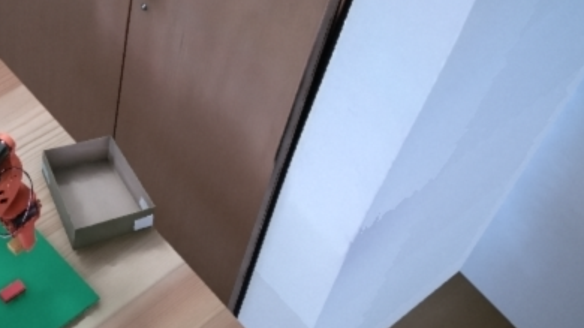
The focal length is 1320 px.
How far does the camera sit from the open box at (89,198), in m?
Answer: 1.75
Does a 0.053 metres opening suffice to grasp the open box at (89,198) across its width?
Answer: Nope.
